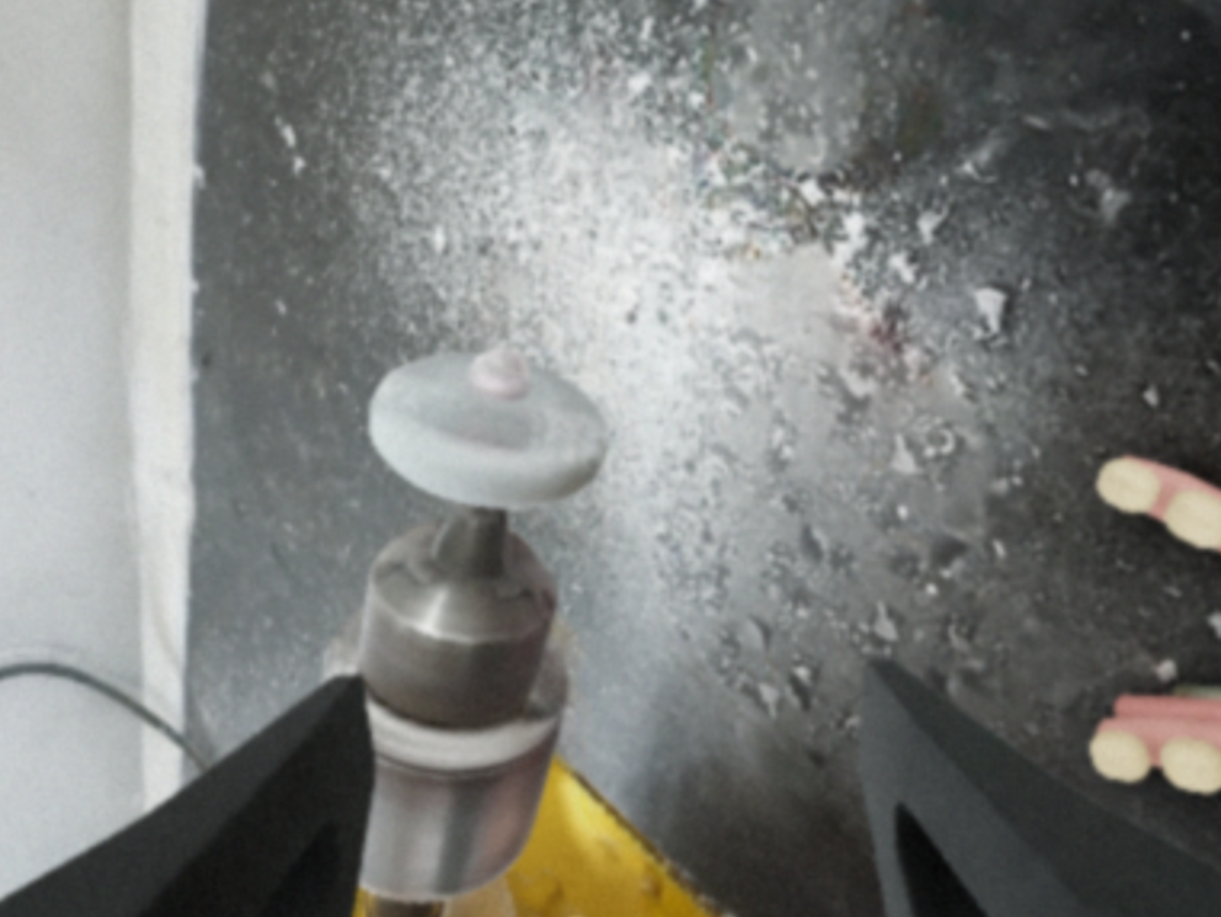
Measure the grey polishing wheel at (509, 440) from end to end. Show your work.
Actual span ≈ 3.3 cm
Opposite edges: (384, 378), (592, 482)
Span in the image = √((592 − 384)² + (482 − 378)²) = 233 px
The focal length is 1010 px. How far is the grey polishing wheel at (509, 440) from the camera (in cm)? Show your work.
Depth = focal length × actual span / span in the image = 1010 × 3.3 / 233 = 14.3 cm
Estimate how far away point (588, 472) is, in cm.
13.7
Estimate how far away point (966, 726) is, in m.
0.088
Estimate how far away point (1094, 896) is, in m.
0.061
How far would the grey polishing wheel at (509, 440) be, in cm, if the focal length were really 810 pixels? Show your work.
Depth = focal length × actual span / span in the image = 810 × 3.3 / 233 = 11.5 cm
